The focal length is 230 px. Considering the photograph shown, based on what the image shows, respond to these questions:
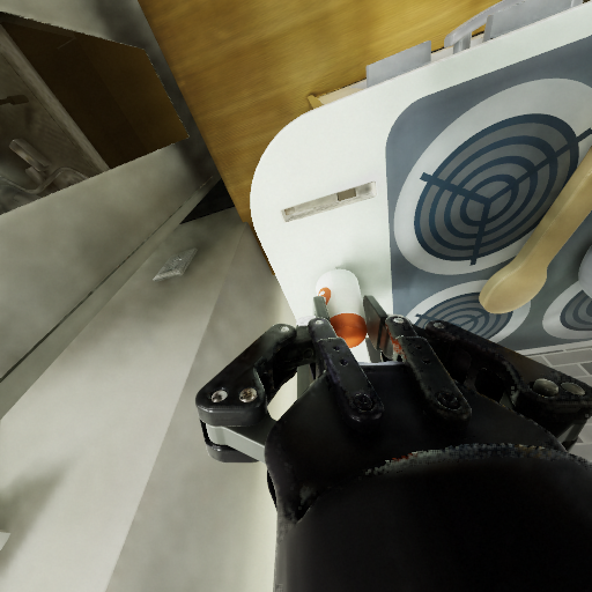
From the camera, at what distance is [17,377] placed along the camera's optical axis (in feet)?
0.803

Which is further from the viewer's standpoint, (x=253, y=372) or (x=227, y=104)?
(x=227, y=104)

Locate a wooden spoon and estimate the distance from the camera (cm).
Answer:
(565, 212), 14.4 cm

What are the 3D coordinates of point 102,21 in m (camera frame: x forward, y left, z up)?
(0.465, 0.387, 0.548)

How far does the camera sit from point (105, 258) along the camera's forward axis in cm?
36.5

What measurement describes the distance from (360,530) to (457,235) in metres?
0.188

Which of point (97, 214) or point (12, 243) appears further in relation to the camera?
point (97, 214)

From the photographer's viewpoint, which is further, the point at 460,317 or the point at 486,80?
the point at 460,317

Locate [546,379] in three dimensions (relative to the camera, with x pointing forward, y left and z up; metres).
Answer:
(0.079, -0.085, -0.029)

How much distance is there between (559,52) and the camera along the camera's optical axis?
106mm

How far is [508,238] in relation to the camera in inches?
6.64

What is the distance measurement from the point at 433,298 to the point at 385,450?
181mm

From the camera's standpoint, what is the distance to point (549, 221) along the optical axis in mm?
152

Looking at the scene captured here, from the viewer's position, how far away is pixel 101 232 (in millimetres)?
367

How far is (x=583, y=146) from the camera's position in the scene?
0.130 metres

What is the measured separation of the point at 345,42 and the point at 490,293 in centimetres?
56.1

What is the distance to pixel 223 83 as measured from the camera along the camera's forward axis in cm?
49.6

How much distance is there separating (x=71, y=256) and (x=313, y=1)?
23.37 inches
